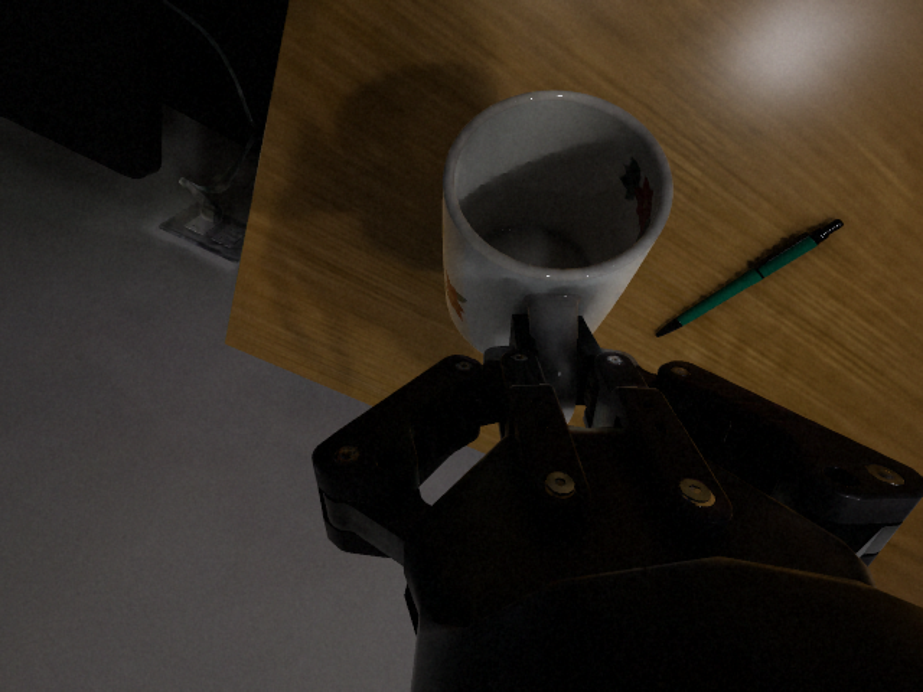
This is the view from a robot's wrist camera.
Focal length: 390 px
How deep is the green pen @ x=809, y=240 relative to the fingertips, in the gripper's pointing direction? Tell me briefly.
It's 5.2 inches.
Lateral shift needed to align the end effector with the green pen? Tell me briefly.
Roughly 8.0 inches right.
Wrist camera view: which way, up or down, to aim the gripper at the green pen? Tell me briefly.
In the picture, up.
